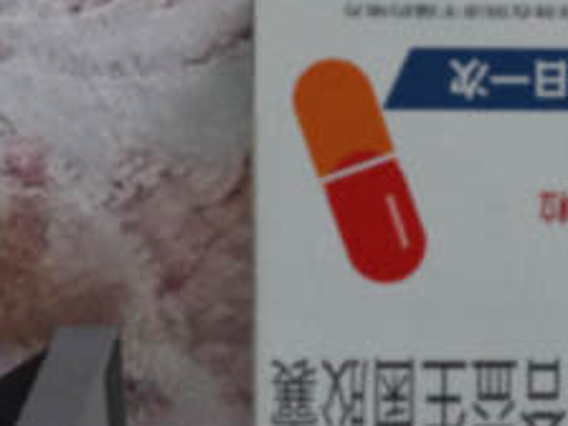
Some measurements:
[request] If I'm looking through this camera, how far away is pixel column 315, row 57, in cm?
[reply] I'd estimate 17.8 cm.
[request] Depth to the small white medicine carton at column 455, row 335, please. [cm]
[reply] Around 18.0 cm.
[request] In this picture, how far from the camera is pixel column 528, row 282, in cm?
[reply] I'd say 17.9 cm.
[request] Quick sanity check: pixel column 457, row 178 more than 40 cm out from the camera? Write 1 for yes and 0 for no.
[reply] 0
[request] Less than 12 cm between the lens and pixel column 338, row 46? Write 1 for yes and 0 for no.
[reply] 0
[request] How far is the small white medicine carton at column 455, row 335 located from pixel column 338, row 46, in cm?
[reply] Best guess: 3.3 cm.
